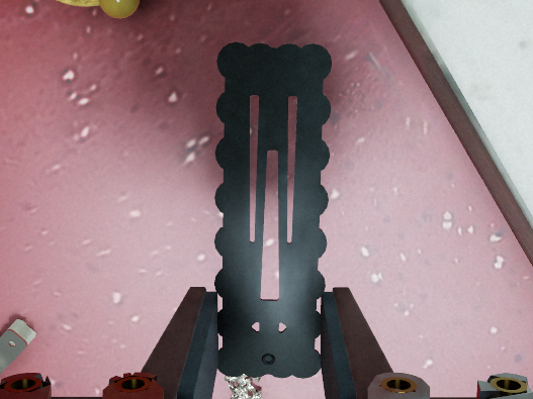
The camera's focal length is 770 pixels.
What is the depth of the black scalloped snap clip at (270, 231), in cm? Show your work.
Physical size ~ 8.3 cm
Edge pixels: (267, 374), (274, 47)
Apparent size = sqrt((274 - 267)**2 + (374 - 47)**2) = 327 px
Distance = focal length * physical size / apparent size = 770 * 8.3 / 327 = 19.5 cm
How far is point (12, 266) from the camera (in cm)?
27.9
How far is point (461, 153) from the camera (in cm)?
27.1
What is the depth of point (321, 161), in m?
0.186
